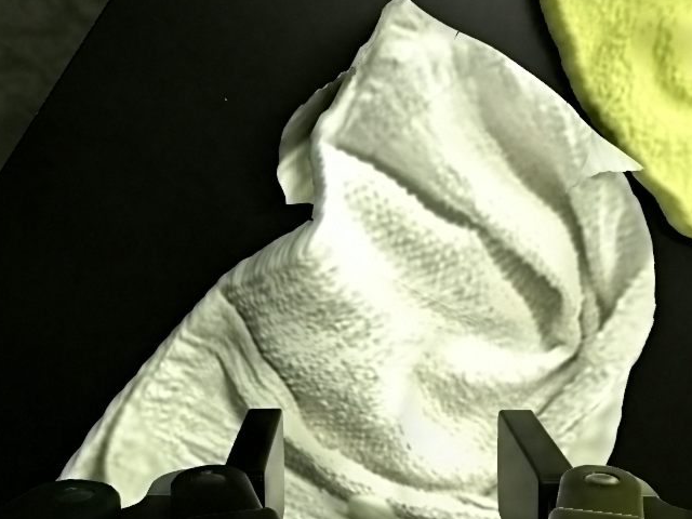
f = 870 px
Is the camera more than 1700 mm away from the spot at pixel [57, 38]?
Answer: no
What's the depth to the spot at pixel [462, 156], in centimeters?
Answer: around 32.4 cm
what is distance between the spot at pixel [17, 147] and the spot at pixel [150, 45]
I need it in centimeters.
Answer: around 7.1 cm
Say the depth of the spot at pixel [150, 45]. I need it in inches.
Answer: around 14.1 in
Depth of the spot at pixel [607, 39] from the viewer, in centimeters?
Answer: around 33.7 cm
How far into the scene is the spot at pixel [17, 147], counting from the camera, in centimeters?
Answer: around 36.6 cm
